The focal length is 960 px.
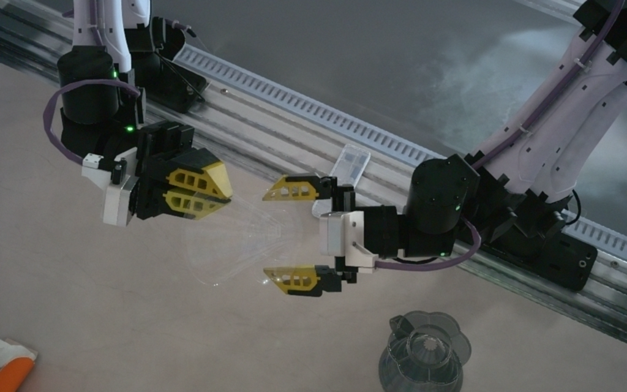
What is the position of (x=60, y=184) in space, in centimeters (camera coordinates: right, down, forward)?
(-34.9, -1.7, 132.5)

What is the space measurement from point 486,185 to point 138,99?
398 millimetres

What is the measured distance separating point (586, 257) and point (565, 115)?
14.40 inches

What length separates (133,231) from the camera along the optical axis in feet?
4.226

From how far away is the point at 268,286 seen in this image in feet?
4.106

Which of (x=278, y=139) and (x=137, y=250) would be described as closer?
(x=137, y=250)

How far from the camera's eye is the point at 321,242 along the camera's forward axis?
37.28 inches

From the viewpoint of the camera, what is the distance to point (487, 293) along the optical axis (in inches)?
49.66

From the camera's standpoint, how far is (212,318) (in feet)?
4.009

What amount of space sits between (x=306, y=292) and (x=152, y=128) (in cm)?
23.6

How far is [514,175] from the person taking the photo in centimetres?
101.7

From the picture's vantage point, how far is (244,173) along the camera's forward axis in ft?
4.428

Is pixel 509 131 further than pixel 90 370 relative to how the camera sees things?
No

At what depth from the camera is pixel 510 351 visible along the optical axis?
121.6 centimetres

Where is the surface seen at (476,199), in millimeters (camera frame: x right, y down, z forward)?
(176, 4, 1037)

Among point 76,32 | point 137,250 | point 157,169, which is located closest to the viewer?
point 157,169

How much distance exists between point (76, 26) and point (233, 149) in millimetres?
393
